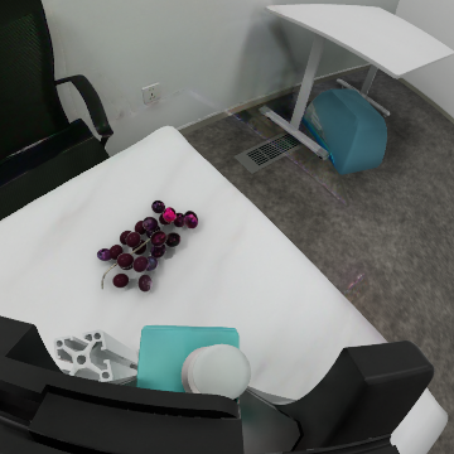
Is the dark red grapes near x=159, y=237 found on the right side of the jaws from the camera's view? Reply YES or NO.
NO
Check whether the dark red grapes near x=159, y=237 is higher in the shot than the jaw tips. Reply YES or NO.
YES
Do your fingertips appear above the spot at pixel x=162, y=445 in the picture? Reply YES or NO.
YES
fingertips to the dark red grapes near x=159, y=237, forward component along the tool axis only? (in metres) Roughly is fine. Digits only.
0.20
